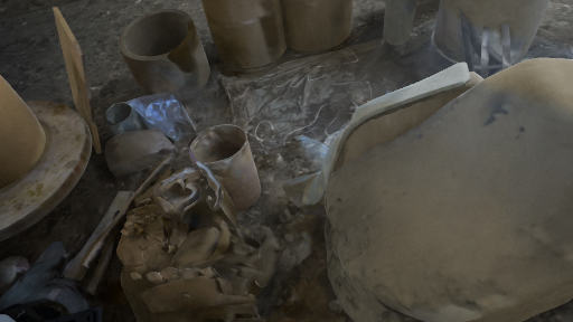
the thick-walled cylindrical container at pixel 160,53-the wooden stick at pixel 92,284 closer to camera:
The wooden stick.
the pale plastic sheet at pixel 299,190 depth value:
0.945 m.
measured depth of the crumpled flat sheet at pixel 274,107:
1.272 m.
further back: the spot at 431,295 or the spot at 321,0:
The spot at 321,0.
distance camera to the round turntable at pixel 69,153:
0.980 m.
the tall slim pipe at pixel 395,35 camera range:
1.284 m.
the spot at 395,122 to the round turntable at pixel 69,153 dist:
0.830 m.
